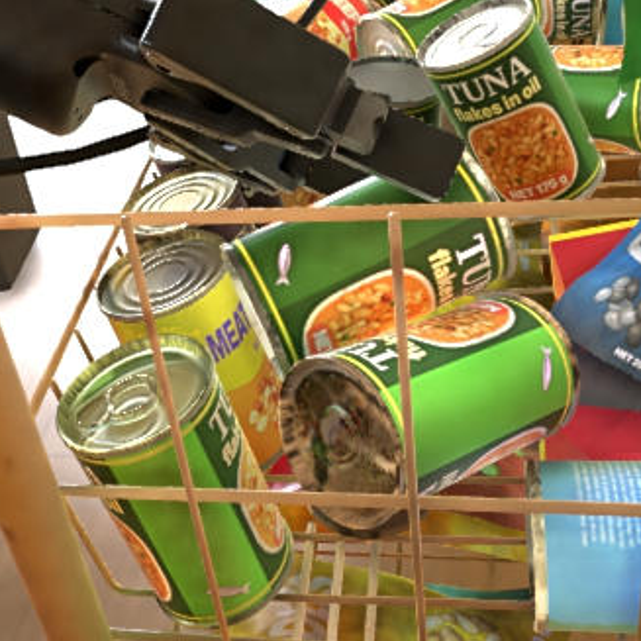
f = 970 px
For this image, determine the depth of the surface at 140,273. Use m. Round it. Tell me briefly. Close to 0.23 m.
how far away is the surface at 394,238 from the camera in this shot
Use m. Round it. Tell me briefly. About 0.22 m.
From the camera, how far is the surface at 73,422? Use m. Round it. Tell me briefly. That's 0.31 m.
